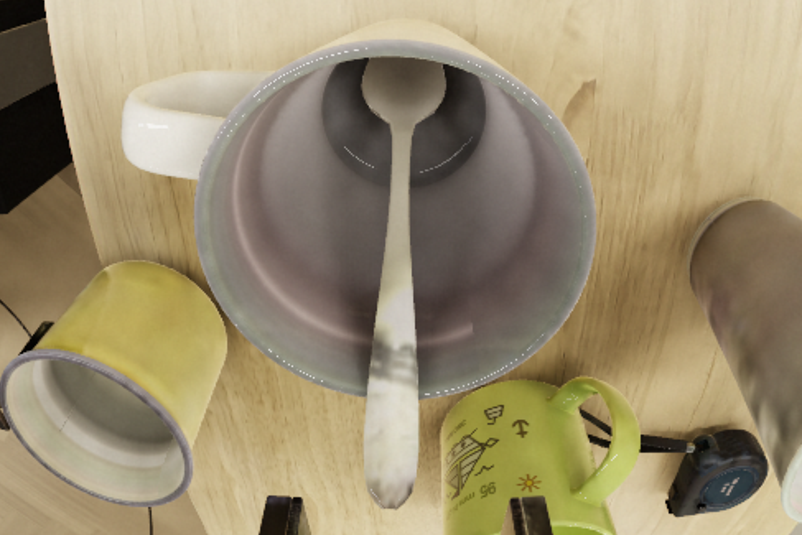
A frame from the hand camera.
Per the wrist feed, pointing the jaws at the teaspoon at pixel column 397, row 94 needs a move up.
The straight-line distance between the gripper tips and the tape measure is 11 inches.
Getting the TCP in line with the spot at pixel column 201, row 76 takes 2 inches to the left and 3 inches up.
